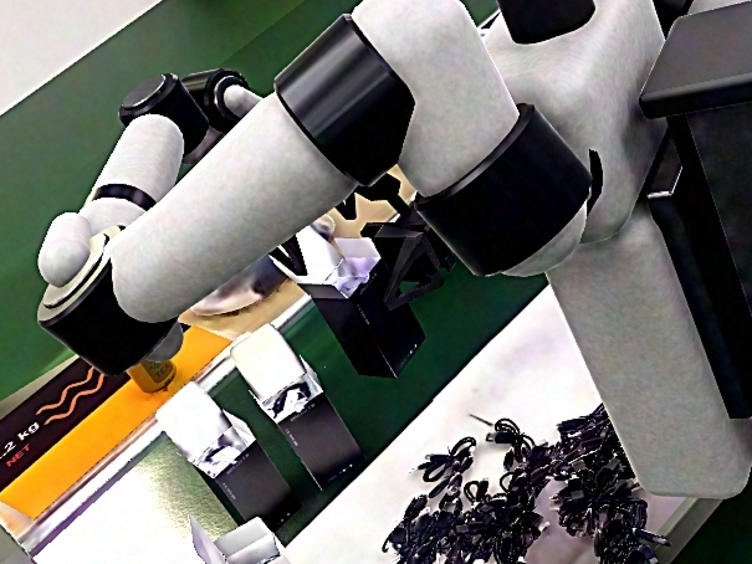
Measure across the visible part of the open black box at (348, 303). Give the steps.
True size ≈ 8.8 cm
Edge pixels: (325, 321), (390, 272)
Apparent size = √((390 - 325)² + (321 - 272)²) = 81 px
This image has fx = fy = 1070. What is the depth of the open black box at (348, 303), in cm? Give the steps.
Distance = focal length × true size / apparent size = 1070 × 8.8 / 81 = 116.2 cm
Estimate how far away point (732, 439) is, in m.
0.850
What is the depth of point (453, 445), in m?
1.250
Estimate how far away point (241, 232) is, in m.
0.654
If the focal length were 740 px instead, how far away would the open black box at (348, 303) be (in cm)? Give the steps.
Distance = focal length × true size / apparent size = 740 × 8.8 / 81 = 80.4 cm
